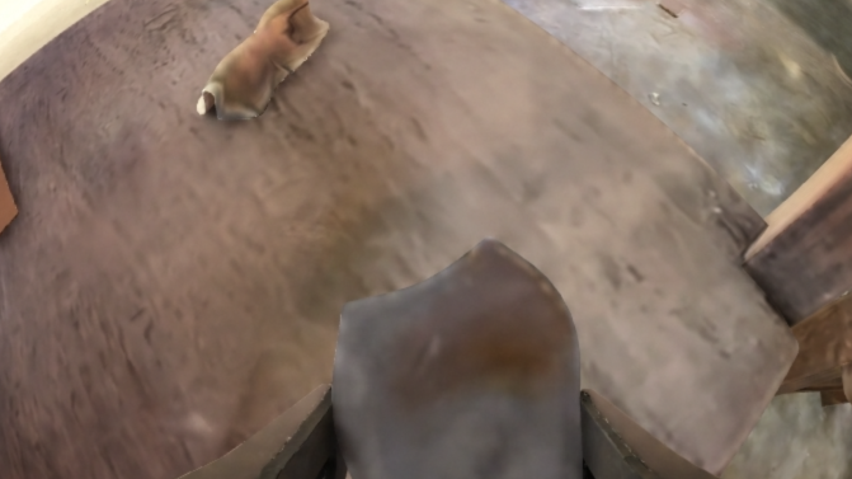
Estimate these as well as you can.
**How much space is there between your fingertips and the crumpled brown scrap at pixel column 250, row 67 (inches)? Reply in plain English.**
Approximately 6.6 in.

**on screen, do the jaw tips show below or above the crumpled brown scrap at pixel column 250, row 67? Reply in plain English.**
The jaw tips appear below the crumpled brown scrap at pixel column 250, row 67 in the picture.

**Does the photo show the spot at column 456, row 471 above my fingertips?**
No.

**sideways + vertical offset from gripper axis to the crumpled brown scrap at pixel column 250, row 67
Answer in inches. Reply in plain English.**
You'd move 3.6 in to the left and 2.6 in up.

